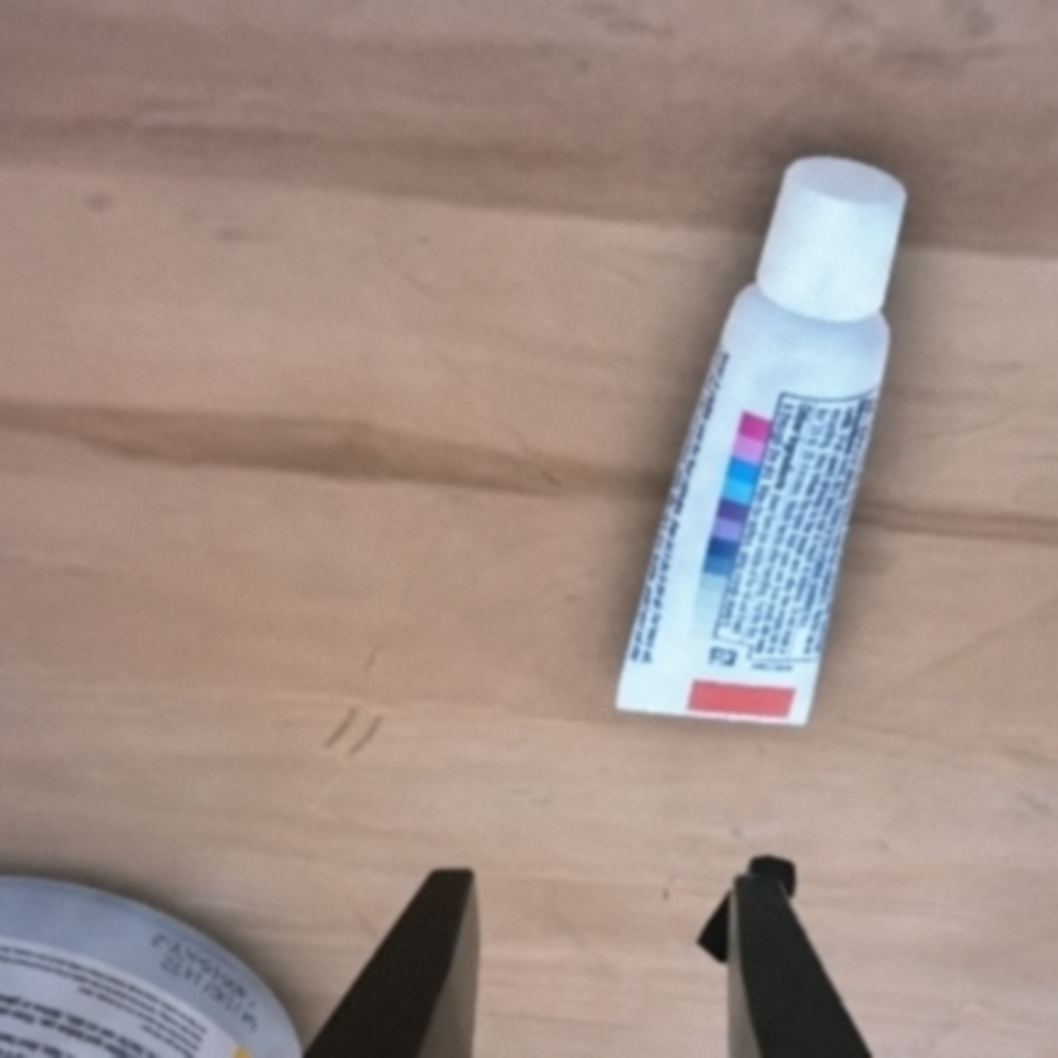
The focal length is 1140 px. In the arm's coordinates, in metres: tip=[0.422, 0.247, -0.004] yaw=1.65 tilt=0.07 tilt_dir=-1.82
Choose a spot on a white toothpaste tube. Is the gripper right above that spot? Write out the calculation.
White toothpaste tube: at (755, 581)
Where the gripper would land: (659, 476)
Gap right in the picture: about 0.015 m
Gap up in the picture: about -0.011 m
Picture right, in the arm's axes = (cos(yaw), sin(yaw)) = (cos(1.65), sin(1.65)) = (-0.079, 0.997)
Picture up, in the arm's axes = (-sin(yaw), cos(yaw)) = (-0.997, -0.079)
Move = gap right * picture right + gap up * picture up = 0.015 * (-0.079, 0.997) + (-0.011) * (-0.997, -0.079) = (0.010, 0.016) m
New position = tip + move = (0.422, 0.247) + (0.010, 0.016) = (0.432, 0.263) m
Distance to move = sqrt(0.010^2 + 0.016^2) = 0.019 m
Lined up (within 0.02 m)? 0.019 < 0.02, so yes
